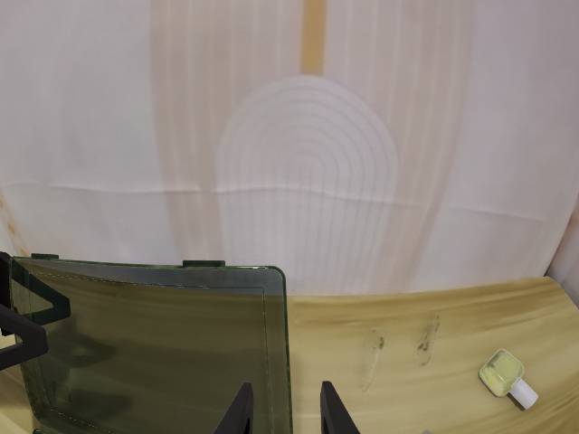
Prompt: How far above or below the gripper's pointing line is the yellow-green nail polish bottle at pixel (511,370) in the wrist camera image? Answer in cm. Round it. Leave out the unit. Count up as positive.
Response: -7

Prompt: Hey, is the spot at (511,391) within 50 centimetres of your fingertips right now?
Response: Yes

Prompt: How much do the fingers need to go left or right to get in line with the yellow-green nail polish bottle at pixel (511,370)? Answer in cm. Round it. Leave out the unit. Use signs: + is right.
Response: 19

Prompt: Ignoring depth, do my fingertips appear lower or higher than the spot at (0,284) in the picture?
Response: Lower

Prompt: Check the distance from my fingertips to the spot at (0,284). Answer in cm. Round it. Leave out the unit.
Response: 22

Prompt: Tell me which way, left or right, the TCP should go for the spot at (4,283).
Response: left

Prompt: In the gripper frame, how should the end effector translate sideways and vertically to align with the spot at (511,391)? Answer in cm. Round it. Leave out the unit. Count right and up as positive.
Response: (19, -9)

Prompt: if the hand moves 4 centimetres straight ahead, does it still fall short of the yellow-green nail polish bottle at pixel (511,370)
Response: No

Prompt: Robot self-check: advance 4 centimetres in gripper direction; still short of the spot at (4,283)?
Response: No

